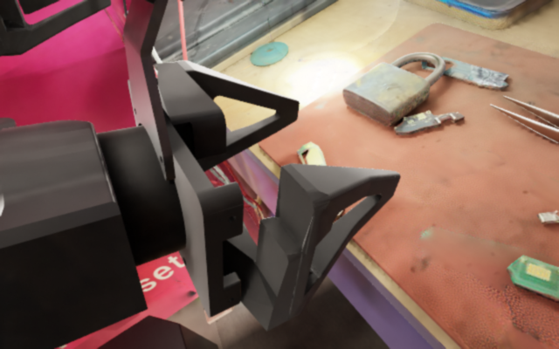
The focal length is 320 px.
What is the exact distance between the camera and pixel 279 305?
0.389 feet

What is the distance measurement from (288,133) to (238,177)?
49.8cm

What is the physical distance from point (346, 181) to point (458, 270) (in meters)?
0.087

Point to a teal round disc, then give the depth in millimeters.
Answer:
(269, 53), 335 millimeters

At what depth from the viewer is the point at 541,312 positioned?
0.445ft

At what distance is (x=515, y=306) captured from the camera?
13.9cm

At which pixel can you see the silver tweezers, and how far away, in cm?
(541, 130), 18.3 cm

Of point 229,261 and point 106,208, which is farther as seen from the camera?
point 229,261

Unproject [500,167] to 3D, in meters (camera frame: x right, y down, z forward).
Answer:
(0.126, -0.004, 0.183)

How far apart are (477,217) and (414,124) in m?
0.074

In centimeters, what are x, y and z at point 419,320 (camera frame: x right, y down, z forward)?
(6.5, 6.8, 14.9)

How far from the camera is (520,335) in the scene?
0.133 metres

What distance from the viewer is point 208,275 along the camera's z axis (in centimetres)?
11.0

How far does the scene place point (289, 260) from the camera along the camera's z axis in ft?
0.341

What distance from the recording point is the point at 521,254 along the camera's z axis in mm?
152

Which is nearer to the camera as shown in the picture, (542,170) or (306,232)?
(306,232)

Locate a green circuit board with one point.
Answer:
(545, 283)

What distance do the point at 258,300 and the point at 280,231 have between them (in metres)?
0.033

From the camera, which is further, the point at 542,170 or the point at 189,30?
the point at 189,30

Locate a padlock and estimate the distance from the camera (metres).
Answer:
[396, 92], 0.217 metres

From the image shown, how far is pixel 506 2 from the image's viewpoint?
257 mm
